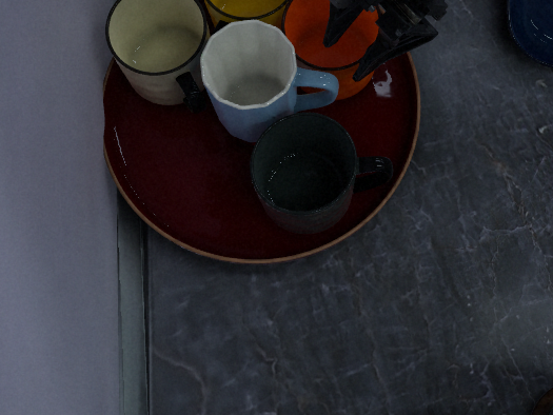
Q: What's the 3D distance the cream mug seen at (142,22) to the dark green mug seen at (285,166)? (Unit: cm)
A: Approx. 19.5 centimeters.
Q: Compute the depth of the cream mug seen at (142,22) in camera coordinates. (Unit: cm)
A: Approx. 95.8 centimeters.
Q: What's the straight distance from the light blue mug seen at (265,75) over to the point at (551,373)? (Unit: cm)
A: Approx. 38.2 centimeters.
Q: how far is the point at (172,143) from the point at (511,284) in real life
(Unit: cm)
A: Approx. 34.3 centimeters.
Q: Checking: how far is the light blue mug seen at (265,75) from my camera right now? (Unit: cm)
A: Approx. 95.5 centimeters.
